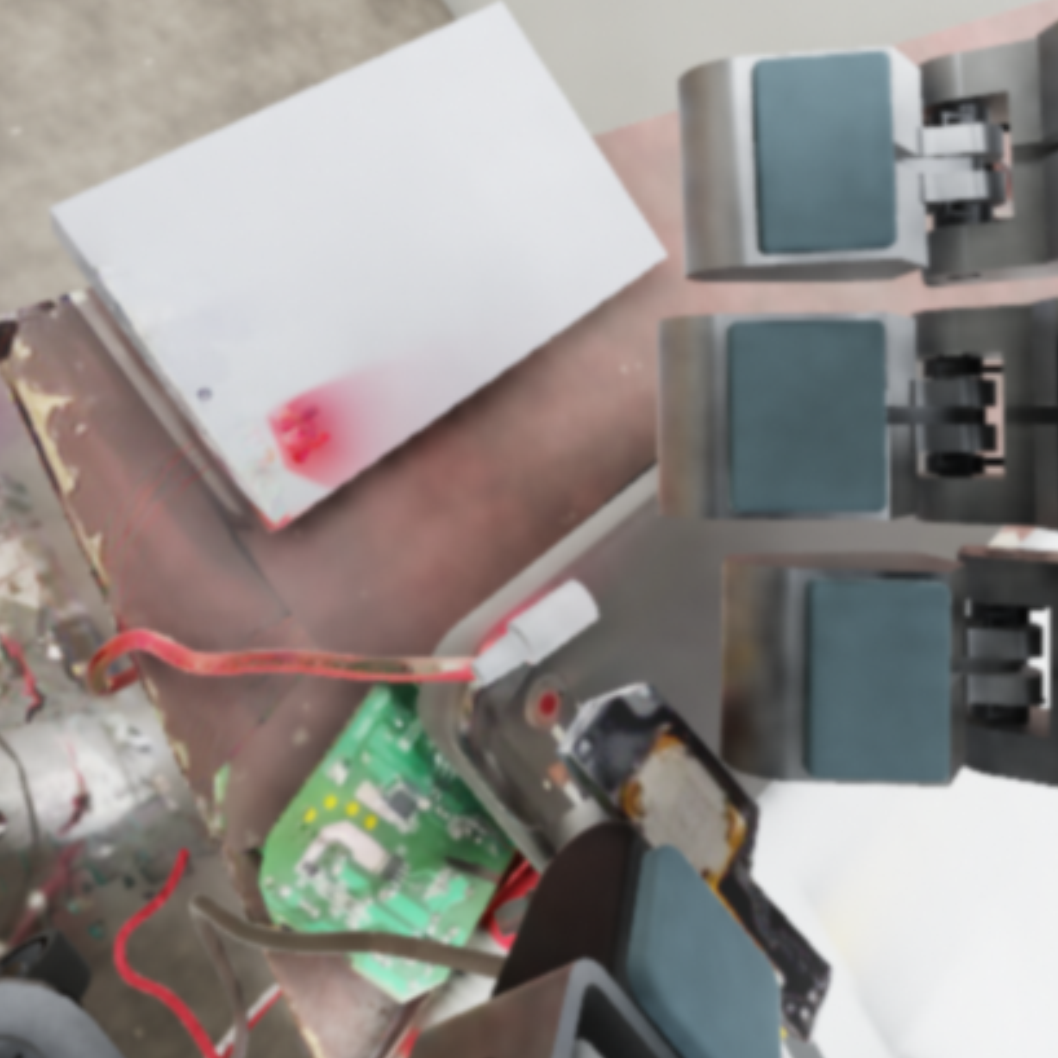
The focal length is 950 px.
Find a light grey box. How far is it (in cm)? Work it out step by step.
Position in the image: (435, 177)
Opposite edges: (269, 106), (470, 393)
Size in pixels = sqrt((470 - 269)**2 + (393 - 106)**2) = 350 px
Physical size ~ 8.3 cm
Depth = focal length * physical size / size in pixels = 950 * 8.3 / 350 = 22.5 cm
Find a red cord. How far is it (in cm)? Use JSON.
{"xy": [159, 989], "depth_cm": 31.3}
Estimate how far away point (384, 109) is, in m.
0.24
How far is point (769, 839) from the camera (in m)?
0.22
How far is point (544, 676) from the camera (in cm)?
17.7
